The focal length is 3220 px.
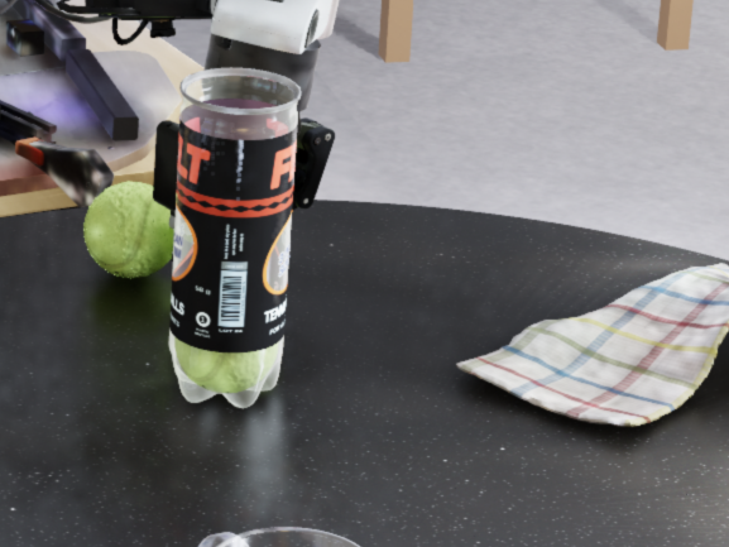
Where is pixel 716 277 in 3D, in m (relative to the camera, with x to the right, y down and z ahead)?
(0.246, 0.003, 2.251)

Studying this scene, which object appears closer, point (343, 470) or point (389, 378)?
point (343, 470)

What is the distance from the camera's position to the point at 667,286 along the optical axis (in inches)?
88.49

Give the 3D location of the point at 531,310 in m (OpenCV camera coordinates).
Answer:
(0.118, 0.026, 2.283)

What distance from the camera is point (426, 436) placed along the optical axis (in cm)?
208.5

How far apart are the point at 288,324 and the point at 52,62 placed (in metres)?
0.598

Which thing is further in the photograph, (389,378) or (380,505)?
(389,378)

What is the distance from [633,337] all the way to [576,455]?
0.497 ft

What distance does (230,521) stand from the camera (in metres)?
1.962

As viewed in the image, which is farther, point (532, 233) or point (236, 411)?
point (532, 233)

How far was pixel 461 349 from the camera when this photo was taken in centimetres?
221.4

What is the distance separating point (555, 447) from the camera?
6.827ft

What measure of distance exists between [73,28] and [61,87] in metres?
0.074

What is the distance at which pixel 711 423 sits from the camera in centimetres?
212.7

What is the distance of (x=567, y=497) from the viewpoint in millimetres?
2017

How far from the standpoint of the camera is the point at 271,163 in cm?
203.4

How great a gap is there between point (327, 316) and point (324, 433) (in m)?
0.187
